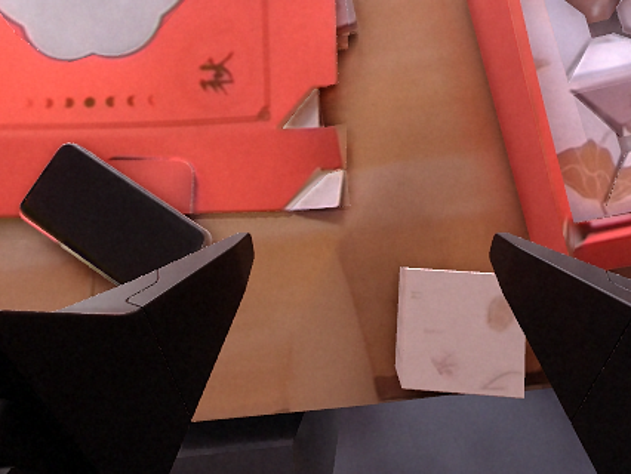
### Gripper needs to face the small white box at (x=473, y=310). What's the shift across and up/down? Use a full sentence.
Centering the claw on the small white box at (x=473, y=310) means moving it 7.7 cm right and 8.9 cm down.

### Shift needed to aim at the surface at (x=619, y=264), excluding any forward motion? Use a full sentence.
For a straight-on approach to the surface at (x=619, y=264), shift the end effector 16.8 cm right and 5.4 cm down.

### Before grasping the surface at (x=97, y=88), what lateral and vertical alignment move is needed? Use a full sentence.
In the wrist camera view, aligning the jaws with the surface at (x=97, y=88) takes a move of 23.6 cm left and 4.3 cm up.

### In this wrist-cam shot, is the black phone at (x=116, y=208) on the left or the right side of the fingers? Tell me briefly.
The black phone at (x=116, y=208) lies to the gripper's left.

### In order to align with the surface at (x=573, y=199), should the arm translate left or right? Use a full sentence.
With the gripper as reference, the surface at (x=573, y=199) sits to the right.

### how far till the fingertips are even with the black phone at (x=116, y=208)
Use a full sentence.
The axial distance from the jaws to the black phone at (x=116, y=208) is 14.2 cm.

